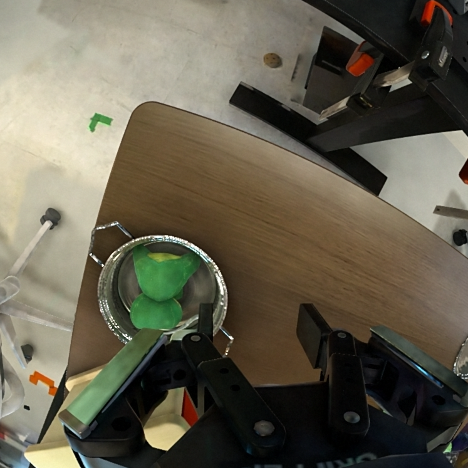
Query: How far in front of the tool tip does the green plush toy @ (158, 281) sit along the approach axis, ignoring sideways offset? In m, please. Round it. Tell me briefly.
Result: About 0.04 m along the axis.
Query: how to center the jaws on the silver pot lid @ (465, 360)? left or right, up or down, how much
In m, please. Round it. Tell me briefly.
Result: Adjust 0.32 m to the right and 0.12 m down.
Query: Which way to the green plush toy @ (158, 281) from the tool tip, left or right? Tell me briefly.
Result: Left, I think.
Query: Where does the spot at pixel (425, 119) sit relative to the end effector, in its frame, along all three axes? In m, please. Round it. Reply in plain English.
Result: 0.30 m to the right, 0.20 m up and 0.22 m forward, gripper frame.
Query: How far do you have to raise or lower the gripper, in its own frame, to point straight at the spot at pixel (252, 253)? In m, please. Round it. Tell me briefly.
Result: Looks like 0.02 m up.
